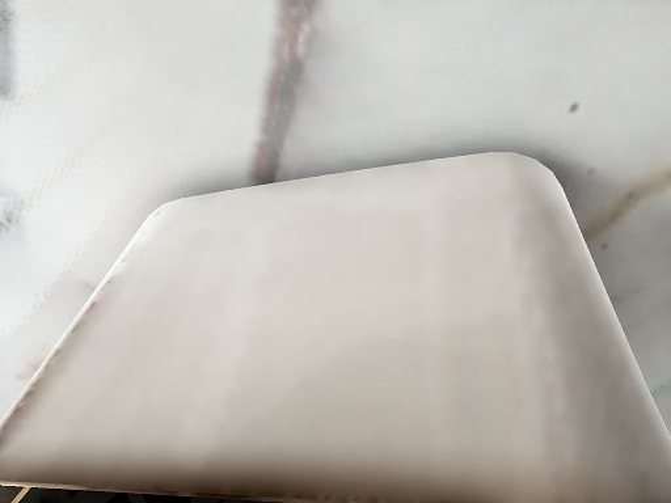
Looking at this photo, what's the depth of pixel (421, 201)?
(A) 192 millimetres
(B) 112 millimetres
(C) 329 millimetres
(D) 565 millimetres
(B) 112 millimetres
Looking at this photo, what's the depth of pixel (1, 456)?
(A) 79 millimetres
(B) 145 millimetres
(A) 79 millimetres
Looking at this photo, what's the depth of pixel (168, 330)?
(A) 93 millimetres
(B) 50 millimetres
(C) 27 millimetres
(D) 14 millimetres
(A) 93 millimetres
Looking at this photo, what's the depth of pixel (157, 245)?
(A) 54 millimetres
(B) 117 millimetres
(B) 117 millimetres
